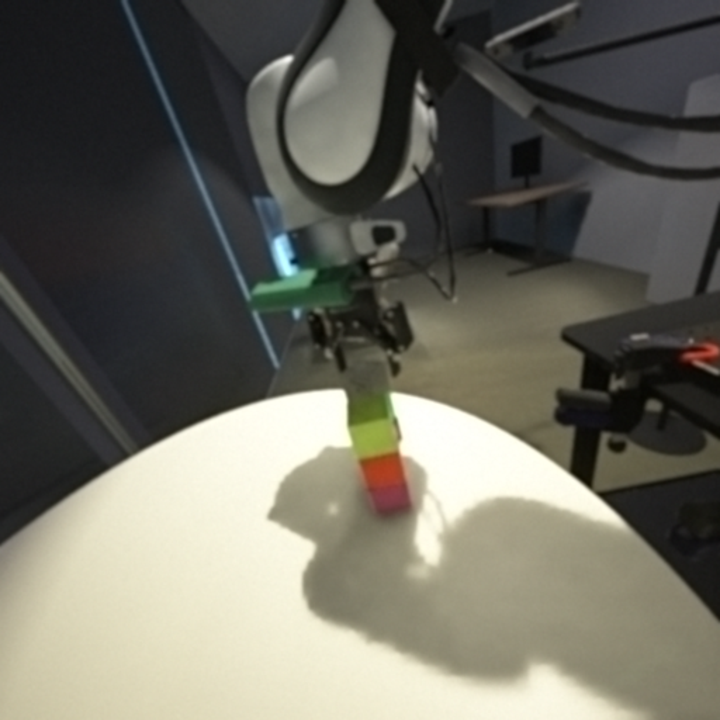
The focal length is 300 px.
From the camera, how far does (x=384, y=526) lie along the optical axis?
1.308ft

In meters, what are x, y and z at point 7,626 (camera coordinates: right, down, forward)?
(-0.463, 0.351, 0.401)

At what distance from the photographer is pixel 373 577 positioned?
0.35 m

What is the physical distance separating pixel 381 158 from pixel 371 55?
49 millimetres

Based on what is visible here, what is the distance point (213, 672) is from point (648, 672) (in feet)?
1.28

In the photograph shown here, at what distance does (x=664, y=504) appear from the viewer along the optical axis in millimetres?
769

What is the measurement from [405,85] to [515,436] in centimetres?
146.8

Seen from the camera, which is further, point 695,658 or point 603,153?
point 695,658

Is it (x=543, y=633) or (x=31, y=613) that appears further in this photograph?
(x=31, y=613)

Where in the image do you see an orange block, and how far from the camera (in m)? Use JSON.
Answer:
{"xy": [388, 474], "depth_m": 0.380}

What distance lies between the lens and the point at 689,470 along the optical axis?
1072mm

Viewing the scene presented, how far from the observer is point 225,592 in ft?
1.22

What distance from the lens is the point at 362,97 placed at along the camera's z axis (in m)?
0.18

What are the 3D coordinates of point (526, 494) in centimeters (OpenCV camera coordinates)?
(21.4, 17.3, 39.2)

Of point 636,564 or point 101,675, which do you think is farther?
point 101,675

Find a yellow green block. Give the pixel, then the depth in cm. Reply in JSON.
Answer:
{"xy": [364, 415], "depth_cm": 35.4}

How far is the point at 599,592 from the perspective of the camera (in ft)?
0.96

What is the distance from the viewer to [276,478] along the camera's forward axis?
51.7 centimetres

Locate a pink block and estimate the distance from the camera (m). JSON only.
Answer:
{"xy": [394, 502], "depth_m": 0.405}

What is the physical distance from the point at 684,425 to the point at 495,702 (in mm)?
1533
